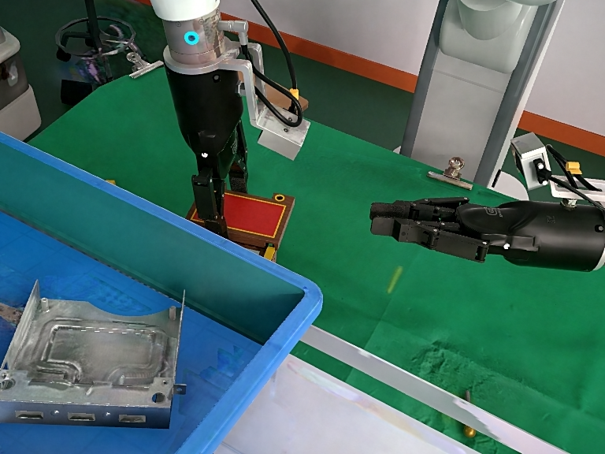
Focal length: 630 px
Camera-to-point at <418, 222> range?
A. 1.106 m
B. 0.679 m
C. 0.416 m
B

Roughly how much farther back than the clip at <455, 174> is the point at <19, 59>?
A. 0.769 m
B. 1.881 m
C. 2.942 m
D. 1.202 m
D

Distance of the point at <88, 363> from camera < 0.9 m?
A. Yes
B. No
A

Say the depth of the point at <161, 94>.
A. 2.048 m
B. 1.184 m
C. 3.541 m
B

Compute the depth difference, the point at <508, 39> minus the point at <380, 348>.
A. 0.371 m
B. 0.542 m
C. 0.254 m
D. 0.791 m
A

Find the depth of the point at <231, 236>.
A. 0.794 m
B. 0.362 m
A

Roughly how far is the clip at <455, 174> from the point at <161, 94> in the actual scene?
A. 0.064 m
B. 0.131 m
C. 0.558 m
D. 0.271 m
C

